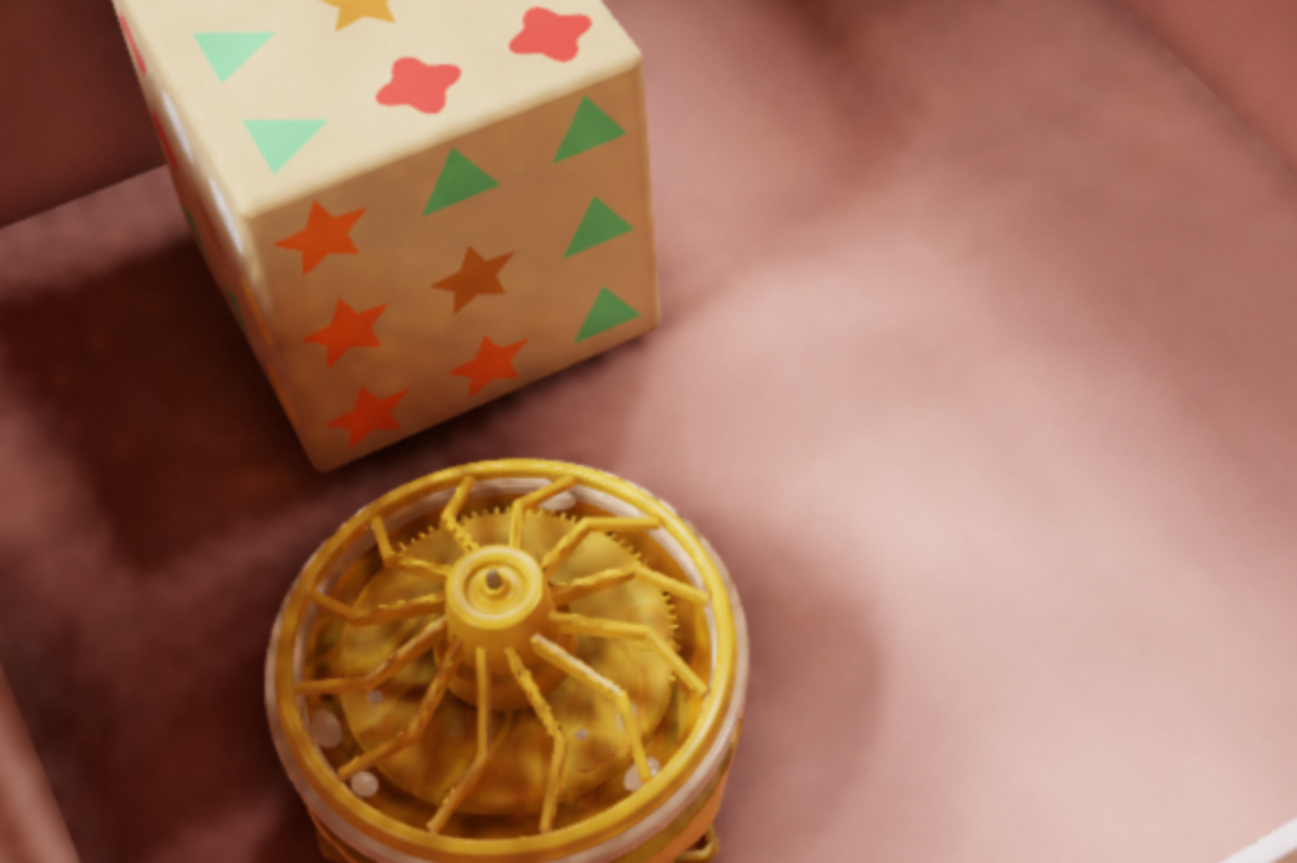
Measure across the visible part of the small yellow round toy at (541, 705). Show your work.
Real size ~ 4.9 cm
Opposite edges: (265, 701), (742, 709)
Size in pixels = sqrt((742 - 265)**2 + (709 - 701)**2) = 477 px
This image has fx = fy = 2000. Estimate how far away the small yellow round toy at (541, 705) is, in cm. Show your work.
Distance = focal length * real size / size in pixels = 2000 * 4.9 / 477 = 20.5 cm
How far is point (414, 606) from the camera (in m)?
0.206
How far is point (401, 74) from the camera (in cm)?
22.7
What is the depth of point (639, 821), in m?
0.199
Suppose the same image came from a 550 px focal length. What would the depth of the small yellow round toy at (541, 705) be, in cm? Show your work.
Distance = focal length * real size / size in pixels = 550 * 4.9 / 477 = 5.6 cm
